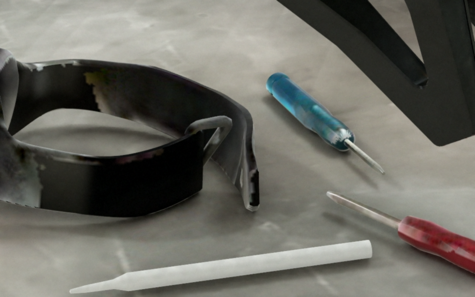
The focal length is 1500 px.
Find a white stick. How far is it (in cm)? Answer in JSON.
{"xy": [202, 271], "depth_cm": 37.3}
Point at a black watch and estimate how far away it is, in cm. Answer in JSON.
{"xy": [177, 96], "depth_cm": 45.4}
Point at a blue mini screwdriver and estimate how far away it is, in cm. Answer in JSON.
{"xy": [308, 117], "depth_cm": 45.6}
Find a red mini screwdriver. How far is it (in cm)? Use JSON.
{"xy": [456, 248], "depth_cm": 37.3}
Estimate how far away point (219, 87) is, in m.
0.499
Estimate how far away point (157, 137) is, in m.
0.462
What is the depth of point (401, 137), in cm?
45.4
